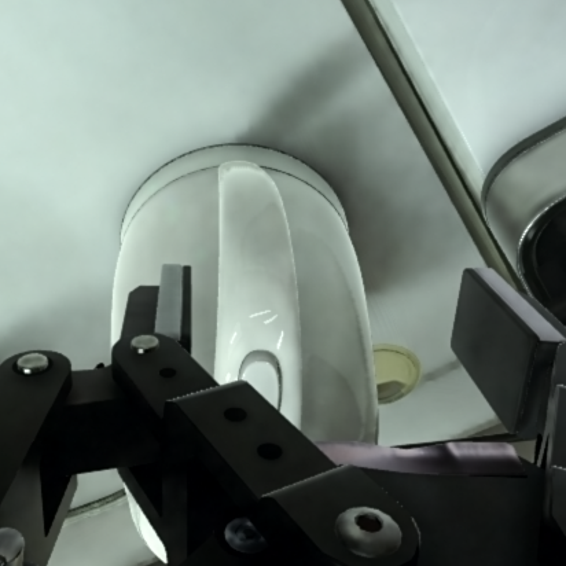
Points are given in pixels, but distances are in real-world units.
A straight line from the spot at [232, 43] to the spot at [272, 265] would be 19.5 cm long.
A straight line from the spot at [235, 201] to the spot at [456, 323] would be 15.9 cm long.
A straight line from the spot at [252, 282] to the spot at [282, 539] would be 20.2 cm long.
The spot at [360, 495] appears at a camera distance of 8.1 cm.
